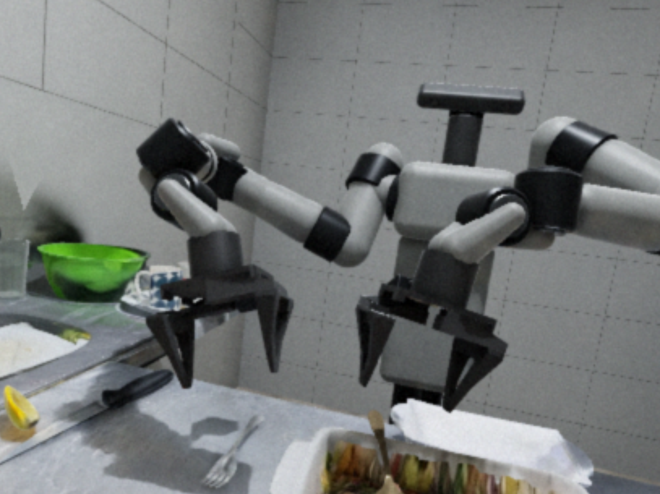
The black-handled knife at (127, 397) — depth? Give it in cm. Round it. Leave out the unit.
61
Compute the depth of the surface at (414, 191) in camera coordinates. Give it in cm. Round it. Leave out the unit.
81
Between the surface at (433, 191) and the surface at (137, 391), which is at greater depth?
surface at (433, 191)
Which is closest to the camera between the surface at (355, 169) and the surface at (104, 279)?
surface at (355, 169)
Quick sanity check: the surface at (72, 295) more than 200 cm out from the camera?
No.
What's the distance between the black-handled knife at (127, 397) and the surface at (72, 295)? Give it in cm. Round it. Leave out the unit.
61
Depth reading at the surface at (427, 399)? Give it in cm. Round it. Leave out the unit.
99
